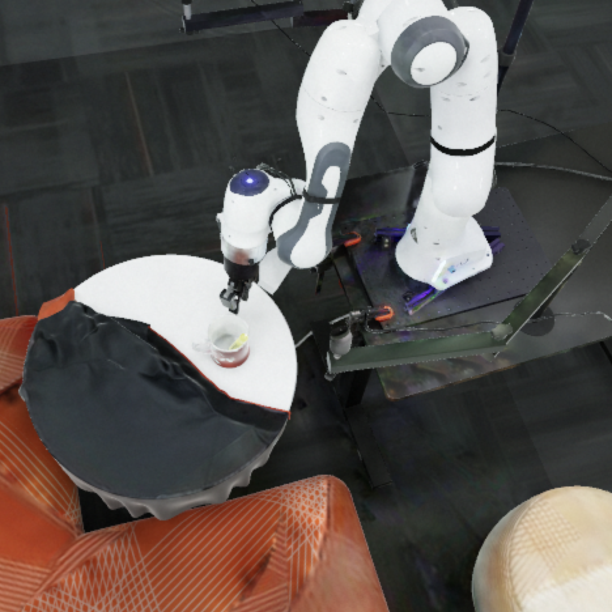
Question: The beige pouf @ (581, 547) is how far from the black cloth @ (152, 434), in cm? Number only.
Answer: 107

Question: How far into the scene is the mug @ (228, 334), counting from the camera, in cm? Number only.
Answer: 160

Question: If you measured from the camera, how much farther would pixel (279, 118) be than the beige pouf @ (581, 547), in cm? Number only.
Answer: 125

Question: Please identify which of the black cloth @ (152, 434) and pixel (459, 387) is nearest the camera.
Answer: black cloth @ (152, 434)

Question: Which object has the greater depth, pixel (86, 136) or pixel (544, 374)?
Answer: pixel (86, 136)

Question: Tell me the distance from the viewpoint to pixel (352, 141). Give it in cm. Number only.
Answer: 113

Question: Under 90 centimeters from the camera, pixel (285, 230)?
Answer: No

